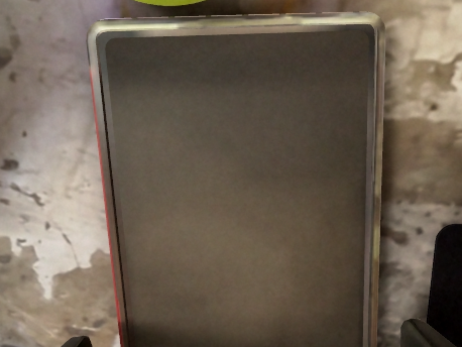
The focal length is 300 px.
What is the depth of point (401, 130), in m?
0.102
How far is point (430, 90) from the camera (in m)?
0.100
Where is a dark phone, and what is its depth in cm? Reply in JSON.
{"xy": [216, 258], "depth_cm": 9.5}
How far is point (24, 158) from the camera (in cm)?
10.7
